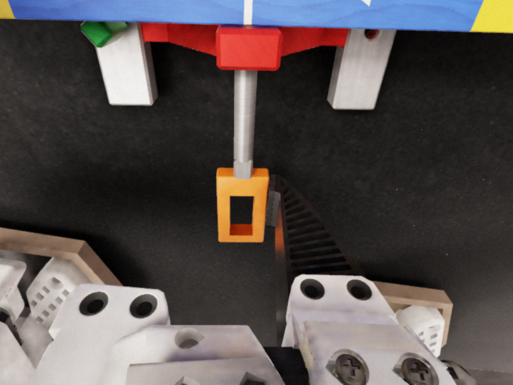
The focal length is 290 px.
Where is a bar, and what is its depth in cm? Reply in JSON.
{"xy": [370, 58], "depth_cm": 11.0}
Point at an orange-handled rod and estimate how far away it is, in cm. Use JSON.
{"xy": [250, 181], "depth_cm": 10.9}
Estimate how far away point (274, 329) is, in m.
0.242
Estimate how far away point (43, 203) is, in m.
0.161
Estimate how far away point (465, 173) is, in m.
0.155
